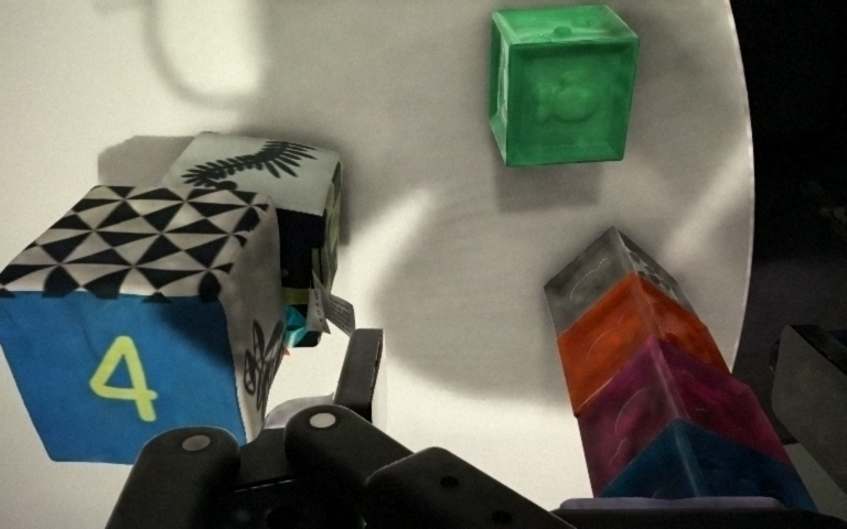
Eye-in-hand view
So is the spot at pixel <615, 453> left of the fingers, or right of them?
Confirmed: right.

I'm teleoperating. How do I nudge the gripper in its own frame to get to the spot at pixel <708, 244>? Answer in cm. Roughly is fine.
Go 12 cm to the right, 4 cm down and 22 cm forward.

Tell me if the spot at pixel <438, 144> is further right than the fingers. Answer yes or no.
no

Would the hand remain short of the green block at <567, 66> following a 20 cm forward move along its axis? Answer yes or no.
no

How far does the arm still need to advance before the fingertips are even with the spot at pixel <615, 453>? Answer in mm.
About 90 mm.

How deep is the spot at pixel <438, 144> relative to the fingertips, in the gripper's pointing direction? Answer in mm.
212 mm or so.

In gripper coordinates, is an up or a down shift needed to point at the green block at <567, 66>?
The gripper should go up.

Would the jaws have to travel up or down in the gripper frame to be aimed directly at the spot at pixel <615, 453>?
For pointing at the spot at pixel <615, 453>, the required vertical shift in the gripper's own frame is down.

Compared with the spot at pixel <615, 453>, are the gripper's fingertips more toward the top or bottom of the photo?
The gripper's fingertips are closer to the top edge than the spot at pixel <615, 453>.

